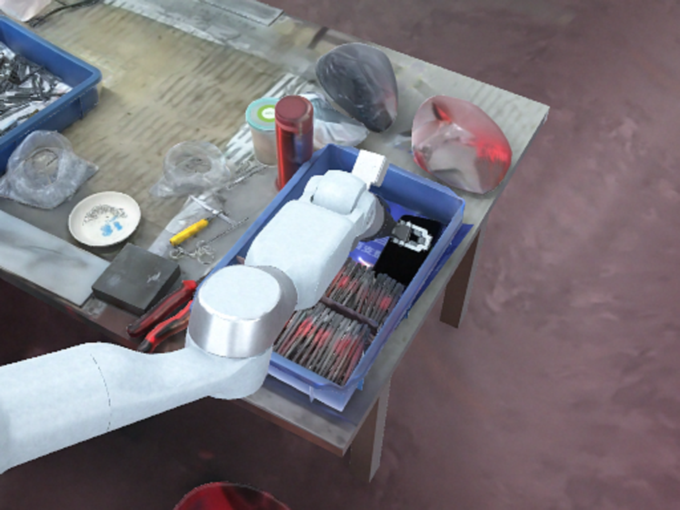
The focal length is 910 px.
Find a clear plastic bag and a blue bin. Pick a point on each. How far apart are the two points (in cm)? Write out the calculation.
Clear plastic bag: at (183, 157), depth ≈ 164.0 cm
Blue bin: at (421, 191), depth ≈ 155.6 cm
Gap in the image plane ≈ 42.6 cm
Depth gap = 164.0 − 155.6 = 8.4 cm
Distance = √(gap in the image plane² + depth gap²) = √(42.6² + 8.4²) = 43.4 cm
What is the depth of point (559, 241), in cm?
239.5
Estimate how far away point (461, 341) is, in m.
2.20
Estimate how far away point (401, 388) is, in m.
2.12
